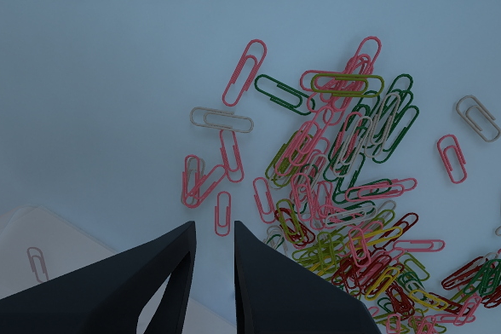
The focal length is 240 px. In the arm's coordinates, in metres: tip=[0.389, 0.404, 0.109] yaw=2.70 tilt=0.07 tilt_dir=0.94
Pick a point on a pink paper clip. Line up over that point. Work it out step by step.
Pink paper clip: at (227, 217)
Where the gripper would land: (217, 215)
Gap right in the picture ~ 0.005 m
Gap up in the picture ~ -0.001 m
Picture right, in the arm's axes = (cos(yaw), sin(yaw)) = (cos(2.70), sin(2.70)) = (-0.904, 0.427)
Picture up, in the arm's axes = (-sin(yaw), cos(yaw)) = (-0.427, -0.904)
Move = gap right * picture right + gap up * picture up = 0.005 * (-0.904, 0.427) + (-0.001) * (-0.427, -0.904) = (-0.004, 0.003) m
New position = tip + move = (0.389, 0.404) + (-0.004, 0.003) = (0.385, 0.407) m
Distance to move = sqrt((-0.004)**2 + 0.003**2) = 0.005 m
Already lined up (within 0.02 m)? 0.005 < 0.02, so yes
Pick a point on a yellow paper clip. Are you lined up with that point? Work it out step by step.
Yellow paper clip: at (370, 243)
Where the gripper would land: (217, 215)
Gap right in the picture ~ 0.080 m
Gap up in the picture ~ -0.013 m
Picture right, in the arm's axes = (cos(yaw), sin(yaw)) = (cos(2.70), sin(2.70)) = (-0.904, 0.427)
Picture up, in the arm's axes = (-sin(yaw), cos(yaw)) = (-0.427, -0.904)
Move = gap right * picture right + gap up * picture up = 0.080 * (-0.904, 0.427) + (-0.013) * (-0.427, -0.904) = (-0.067, 0.046) m
New position = tip + move = (0.389, 0.404) + (-0.067, 0.046) = (0.322, 0.450) m
Distance to move = sqrt((-0.067)**2 + 0.046**2) = 0.081 m
Lined up (within 0.02 m)? 0.081 >= 0.02, so no
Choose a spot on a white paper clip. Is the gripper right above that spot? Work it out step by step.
White paper clip: at (217, 113)
Where the gripper would land: (217, 215)
Gap right in the picture ~ 0.001 m
Gap up in the picture ~ 0.054 m
Picture right, in the arm's axes = (cos(yaw), sin(yaw)) = (cos(2.70), sin(2.70)) = (-0.904, 0.427)
Picture up, in the arm's axes = (-sin(yaw), cos(yaw)) = (-0.427, -0.904)
Move = gap right * picture right + gap up * picture up = 0.001 * (-0.904, 0.427) + 0.054 * (-0.427, -0.904) = (-0.024, -0.048) m
New position = tip + move = (0.389, 0.404) + (-0.024, -0.048) = (0.365, 0.356) m
Distance to move = sqrt((-0.024)**2 + (-0.048)**2) = 0.054 m
Lined up (within 0.02 m)? 0.054 >= 0.02, so no
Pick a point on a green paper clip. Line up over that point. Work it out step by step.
Green paper clip: at (397, 141)
Where the gripper would land: (217, 215)
Gap right in the picture ~ 0.082 m
Gap up in the picture ~ 0.041 m
Picture right, in the arm's axes = (cos(yaw), sin(yaw)) = (cos(2.70), sin(2.70)) = (-0.904, 0.427)
Picture up, in the arm's axes = (-sin(yaw), cos(yaw)) = (-0.427, -0.904)
Move = gap right * picture right + gap up * picture up = 0.082 * (-0.904, 0.427) + 0.041 * (-0.427, -0.904) = (-0.092, -0.002) m
New position = tip + move = (0.389, 0.404) + (-0.092, -0.002) = (0.297, 0.402) m
Distance to move = sqrt((-0.092)**2 + (-0.002)**2) = 0.092 m
Already lined up (within 0.02 m)? 0.092 >= 0.02, so no
